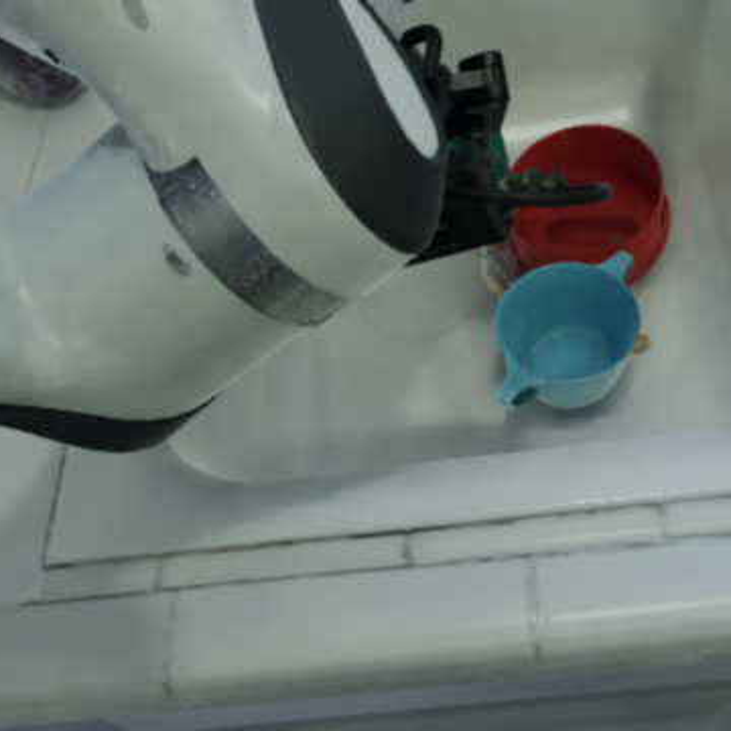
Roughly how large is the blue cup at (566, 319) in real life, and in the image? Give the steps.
True span ≈ 10.2 cm
Endpoints: (565, 262), (570, 407)
Apparent span = sqrt((570 - 565)^2 + (407 - 262)^2) = 145 px
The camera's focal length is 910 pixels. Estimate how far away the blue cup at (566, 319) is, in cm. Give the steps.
Depth = focal length * true span / apparent span = 910 * 10.2 / 145 = 64.0 cm
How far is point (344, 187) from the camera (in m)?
0.270
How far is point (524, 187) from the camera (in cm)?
39.4
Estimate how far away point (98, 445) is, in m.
0.325
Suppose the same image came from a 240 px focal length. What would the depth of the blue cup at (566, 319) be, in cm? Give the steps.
Depth = focal length * true span / apparent span = 240 * 10.2 / 145 = 16.9 cm
